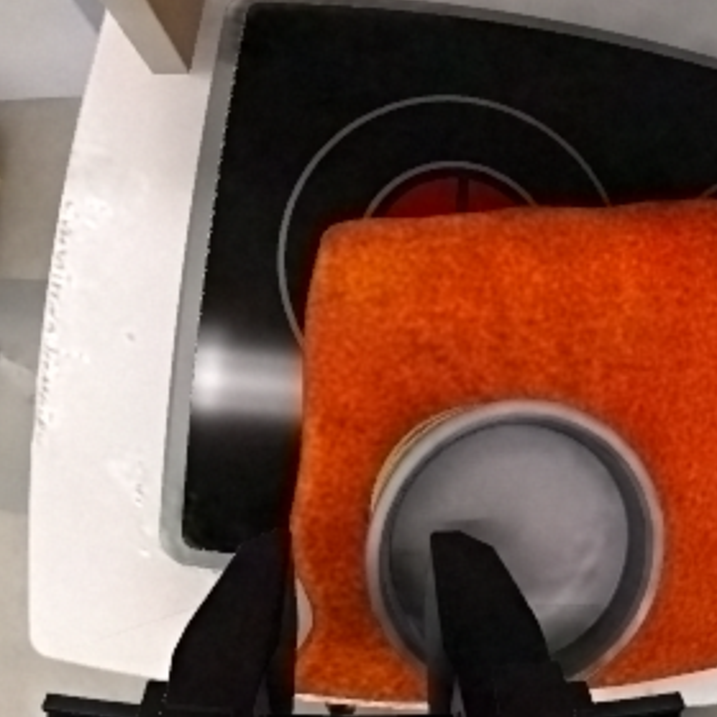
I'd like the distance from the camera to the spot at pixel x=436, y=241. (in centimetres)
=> Somewhere near 18.8 centimetres.
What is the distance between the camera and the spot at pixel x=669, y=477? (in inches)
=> 7.2 inches.
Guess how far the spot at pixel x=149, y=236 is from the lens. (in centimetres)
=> Approximately 20.5 centimetres.
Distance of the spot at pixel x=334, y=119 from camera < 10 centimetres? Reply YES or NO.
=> NO
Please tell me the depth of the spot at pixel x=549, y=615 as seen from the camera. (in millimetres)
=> It's about 138 millimetres away.
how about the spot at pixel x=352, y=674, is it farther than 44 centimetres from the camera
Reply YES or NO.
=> NO
